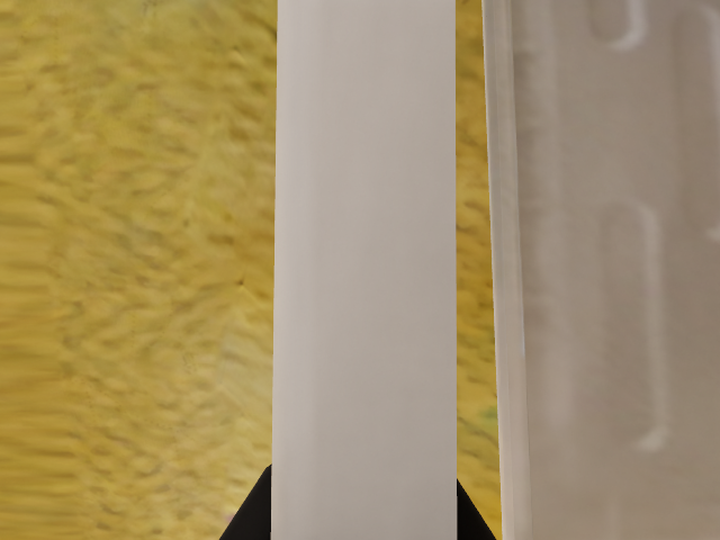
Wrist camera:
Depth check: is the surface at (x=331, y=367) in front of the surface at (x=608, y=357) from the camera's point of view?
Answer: Yes
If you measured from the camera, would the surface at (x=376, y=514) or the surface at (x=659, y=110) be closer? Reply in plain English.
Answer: Between the surface at (x=659, y=110) and the surface at (x=376, y=514), the nearer to the camera turns out to be the surface at (x=376, y=514).
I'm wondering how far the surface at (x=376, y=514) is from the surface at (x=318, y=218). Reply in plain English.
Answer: The surface at (x=318, y=218) and the surface at (x=376, y=514) are 3.3 cm apart.
